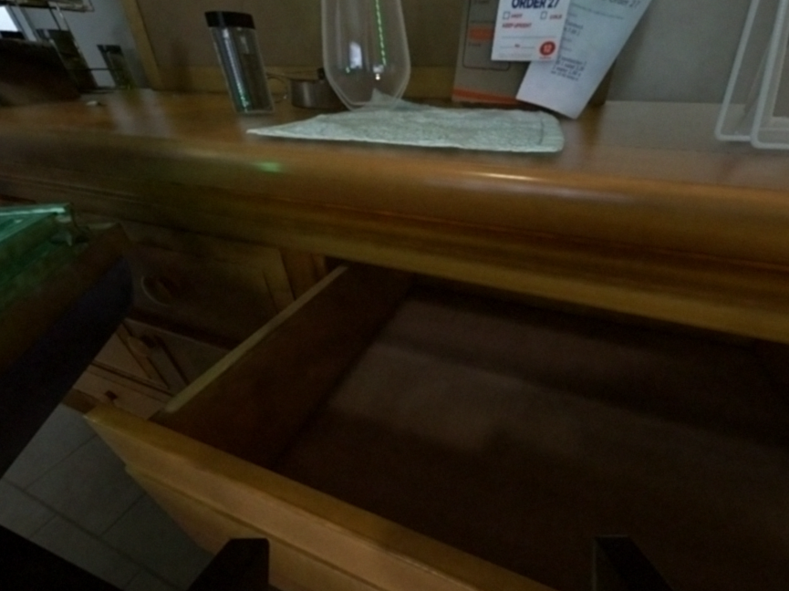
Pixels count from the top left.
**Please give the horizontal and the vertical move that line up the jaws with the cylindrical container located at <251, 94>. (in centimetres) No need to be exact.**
20 centimetres to the left, then 28 centimetres up

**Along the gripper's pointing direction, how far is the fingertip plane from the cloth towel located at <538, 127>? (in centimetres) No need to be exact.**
19 centimetres

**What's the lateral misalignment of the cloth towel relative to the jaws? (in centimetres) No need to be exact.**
9 centimetres to the right

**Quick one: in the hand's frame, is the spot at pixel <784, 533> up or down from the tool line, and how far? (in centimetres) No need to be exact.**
12 centimetres down

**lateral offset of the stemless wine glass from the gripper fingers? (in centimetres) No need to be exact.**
6 centimetres to the left

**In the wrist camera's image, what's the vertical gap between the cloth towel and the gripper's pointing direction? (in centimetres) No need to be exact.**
19 centimetres up

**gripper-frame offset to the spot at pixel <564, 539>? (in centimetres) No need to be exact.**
10 centimetres to the right, then 13 centimetres down, then 18 centimetres forward

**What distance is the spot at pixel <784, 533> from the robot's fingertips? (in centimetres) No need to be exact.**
35 centimetres

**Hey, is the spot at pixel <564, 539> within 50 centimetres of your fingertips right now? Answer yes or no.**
yes

